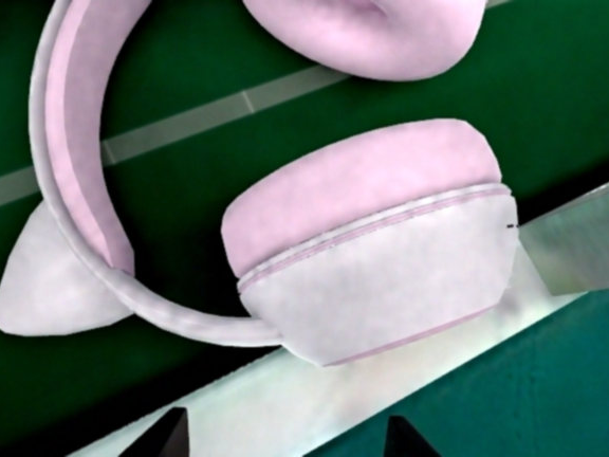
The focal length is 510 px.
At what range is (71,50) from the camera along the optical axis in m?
0.185

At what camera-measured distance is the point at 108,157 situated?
214 mm

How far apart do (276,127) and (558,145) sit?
0.144 m

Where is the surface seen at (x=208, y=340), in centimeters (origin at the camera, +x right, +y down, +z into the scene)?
(-3.1, 3.6, 16.2)

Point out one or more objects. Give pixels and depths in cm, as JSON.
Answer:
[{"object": "white pink cat ear headphones", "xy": [376, 236], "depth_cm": 13.9}]

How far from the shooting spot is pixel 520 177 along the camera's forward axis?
24.9 centimetres

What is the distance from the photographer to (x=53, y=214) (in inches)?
6.67

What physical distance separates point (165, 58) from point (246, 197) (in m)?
0.108

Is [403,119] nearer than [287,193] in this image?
No

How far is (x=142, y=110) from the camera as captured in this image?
222mm

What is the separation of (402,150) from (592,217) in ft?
0.307

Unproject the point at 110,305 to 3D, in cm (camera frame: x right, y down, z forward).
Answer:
(-6.6, 2.6, 17.1)

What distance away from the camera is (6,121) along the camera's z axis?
21.0 cm

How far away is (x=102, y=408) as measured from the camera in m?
0.192

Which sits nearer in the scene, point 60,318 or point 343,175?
point 343,175

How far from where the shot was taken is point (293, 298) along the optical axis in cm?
14.8

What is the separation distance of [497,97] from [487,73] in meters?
0.014

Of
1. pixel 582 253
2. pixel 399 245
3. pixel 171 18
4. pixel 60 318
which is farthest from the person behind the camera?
pixel 171 18
